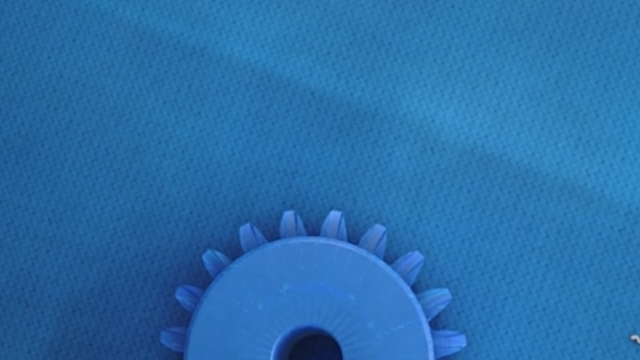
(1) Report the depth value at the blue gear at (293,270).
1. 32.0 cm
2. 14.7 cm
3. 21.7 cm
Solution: 3
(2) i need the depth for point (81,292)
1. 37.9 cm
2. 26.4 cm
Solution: 2
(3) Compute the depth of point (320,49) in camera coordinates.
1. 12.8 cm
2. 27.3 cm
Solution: 2
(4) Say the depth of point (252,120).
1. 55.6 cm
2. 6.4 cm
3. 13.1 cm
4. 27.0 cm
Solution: 4
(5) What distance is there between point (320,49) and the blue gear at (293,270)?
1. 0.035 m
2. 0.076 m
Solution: 2
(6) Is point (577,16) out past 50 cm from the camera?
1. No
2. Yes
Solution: 1
